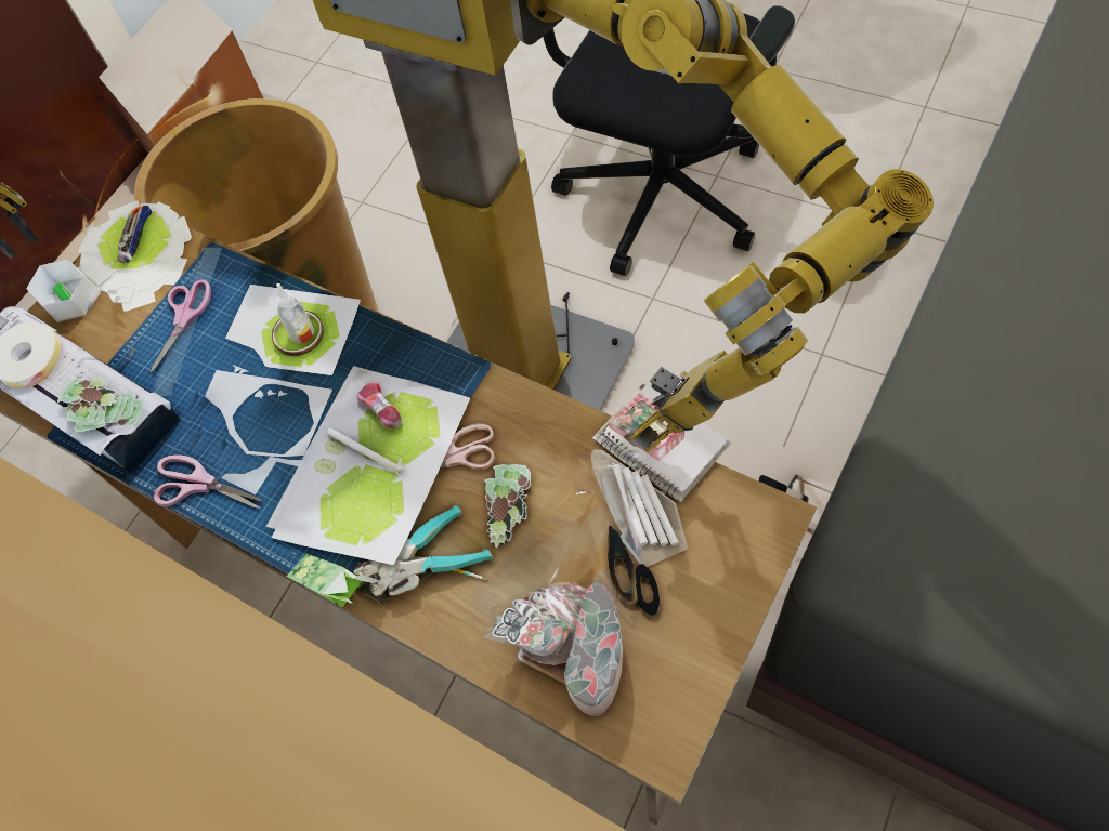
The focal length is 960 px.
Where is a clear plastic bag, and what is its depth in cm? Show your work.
Position in the image: (624, 488)
Endpoints: (620, 463), (668, 557)
Apparent span = √((668 - 620)² + (557 - 463)²) = 106 px
Physical span ≈ 16.1 cm
Depth = focal length · physical span / apparent span = 960 · 16.1 / 106 = 145.8 cm
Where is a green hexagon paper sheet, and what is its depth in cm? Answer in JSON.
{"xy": [258, 299], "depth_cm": 168.5}
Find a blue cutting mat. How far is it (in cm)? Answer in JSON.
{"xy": [406, 356], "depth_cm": 160.0}
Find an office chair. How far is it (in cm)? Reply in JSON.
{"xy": [688, 122], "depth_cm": 214.5}
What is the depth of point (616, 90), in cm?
221.6
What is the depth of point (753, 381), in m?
1.069
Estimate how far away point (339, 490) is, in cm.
147.9
